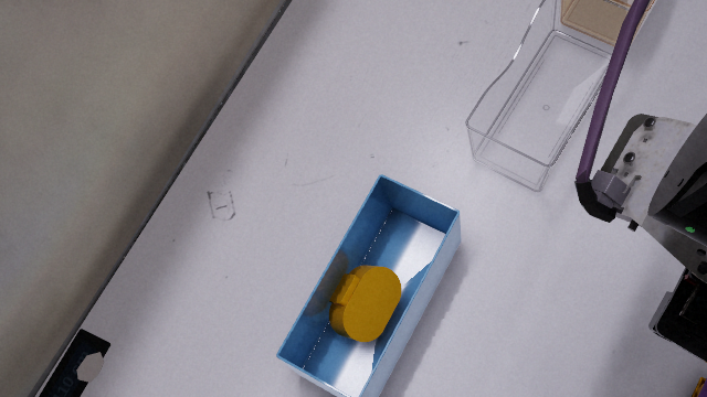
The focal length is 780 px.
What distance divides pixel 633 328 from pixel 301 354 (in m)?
0.27

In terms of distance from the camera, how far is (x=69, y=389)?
2.208ft

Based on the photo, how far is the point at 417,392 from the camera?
63.2cm

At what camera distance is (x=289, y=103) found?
0.74m

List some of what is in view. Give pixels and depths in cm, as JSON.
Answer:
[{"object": "oval yellow toy brick", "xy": [354, 297], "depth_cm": 61.5}]

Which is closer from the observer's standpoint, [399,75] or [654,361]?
[654,361]

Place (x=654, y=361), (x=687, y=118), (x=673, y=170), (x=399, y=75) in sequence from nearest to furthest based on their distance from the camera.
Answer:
1. (x=673, y=170)
2. (x=654, y=361)
3. (x=687, y=118)
4. (x=399, y=75)

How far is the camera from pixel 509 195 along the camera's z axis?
2.230 ft

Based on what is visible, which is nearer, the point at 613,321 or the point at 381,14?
the point at 613,321

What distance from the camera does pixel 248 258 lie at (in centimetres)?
69.3

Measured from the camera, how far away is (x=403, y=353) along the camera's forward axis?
2.115 ft

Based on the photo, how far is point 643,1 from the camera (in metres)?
0.37

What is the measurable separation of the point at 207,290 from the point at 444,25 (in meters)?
0.34

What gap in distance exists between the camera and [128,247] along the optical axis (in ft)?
2.40

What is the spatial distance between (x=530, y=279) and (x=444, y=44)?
0.24 m

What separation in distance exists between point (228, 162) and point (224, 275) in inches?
4.29

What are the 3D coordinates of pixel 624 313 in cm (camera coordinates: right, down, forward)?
(22.0, 9.4, 63.1)

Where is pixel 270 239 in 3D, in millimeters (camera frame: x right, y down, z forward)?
(-75, 37, 696)
